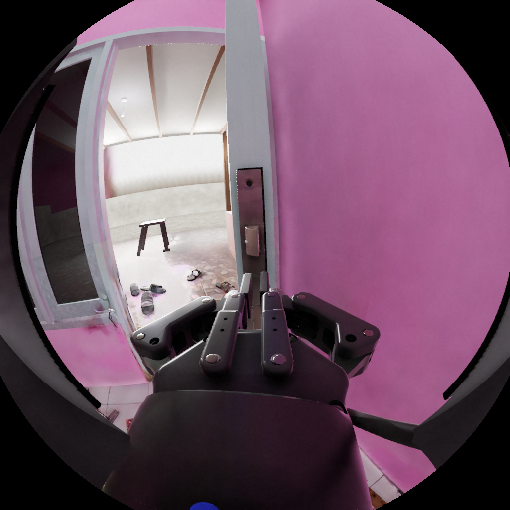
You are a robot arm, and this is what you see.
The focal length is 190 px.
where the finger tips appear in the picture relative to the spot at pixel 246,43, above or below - below
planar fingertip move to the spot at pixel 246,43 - left 1.1 centimetres, up 24.9 centimetres
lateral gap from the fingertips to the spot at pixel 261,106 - right 0.3 centimetres
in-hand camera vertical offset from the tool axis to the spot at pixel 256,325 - down 5.6 centimetres
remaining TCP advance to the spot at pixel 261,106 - 2.4 centimetres
